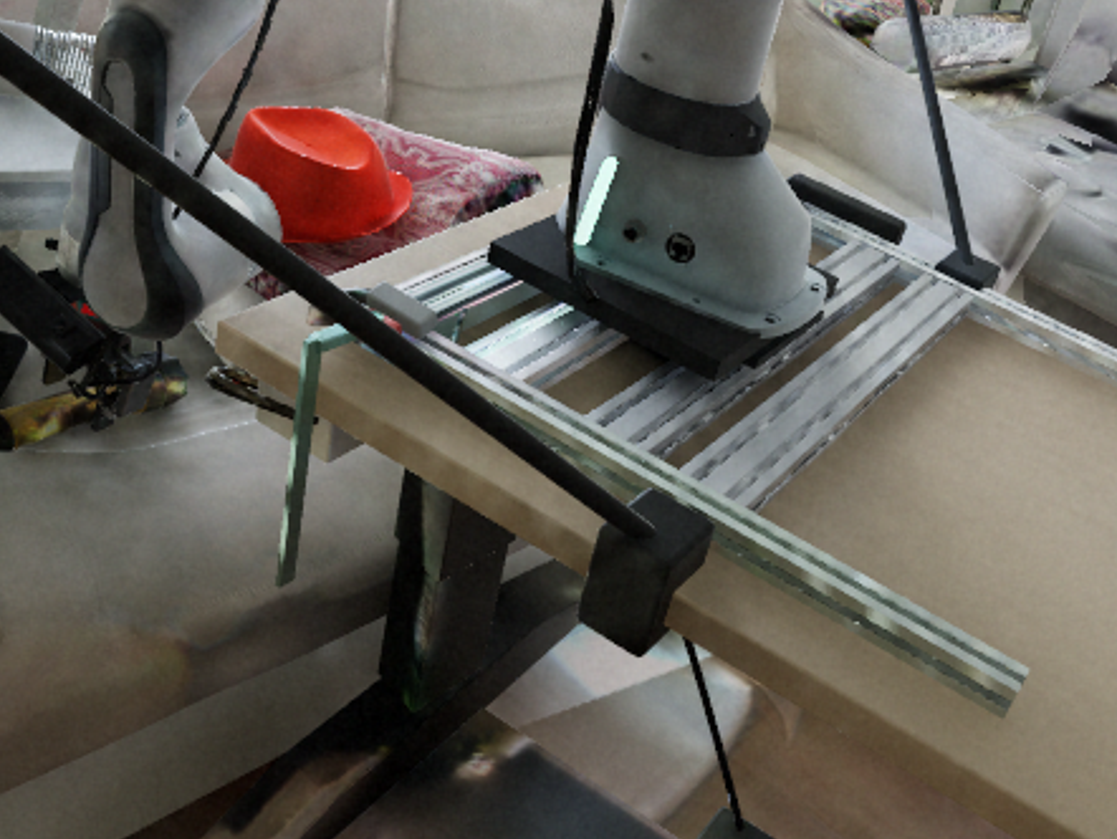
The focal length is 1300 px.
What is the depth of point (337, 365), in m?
0.871
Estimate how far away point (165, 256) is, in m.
1.001
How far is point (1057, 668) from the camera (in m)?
0.795
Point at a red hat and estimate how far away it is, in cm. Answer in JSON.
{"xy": [324, 180], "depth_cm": 144.8}
